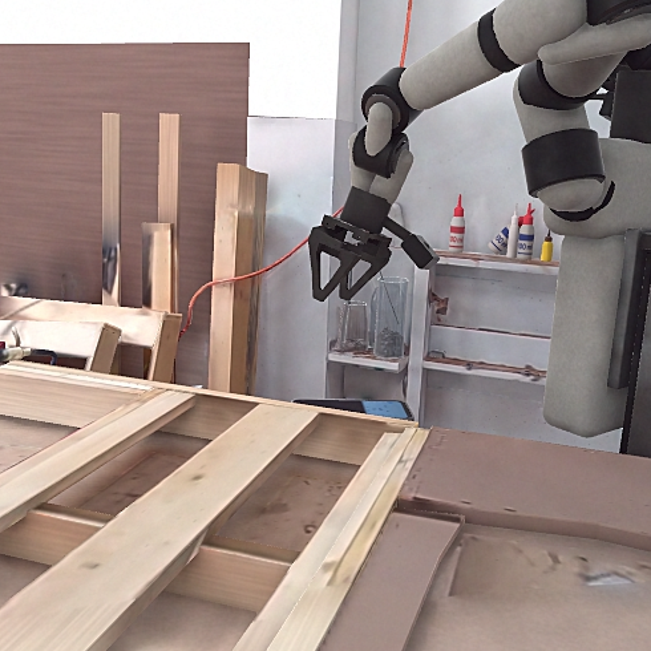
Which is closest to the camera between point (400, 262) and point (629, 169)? point (629, 169)
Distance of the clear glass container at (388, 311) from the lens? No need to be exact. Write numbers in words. one hundred ninety-nine centimetres
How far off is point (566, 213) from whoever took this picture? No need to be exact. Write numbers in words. one hundred three centimetres
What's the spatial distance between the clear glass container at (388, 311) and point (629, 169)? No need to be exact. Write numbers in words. one hundred four centimetres
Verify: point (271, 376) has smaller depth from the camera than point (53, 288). yes
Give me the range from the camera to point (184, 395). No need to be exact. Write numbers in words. ninety-seven centimetres
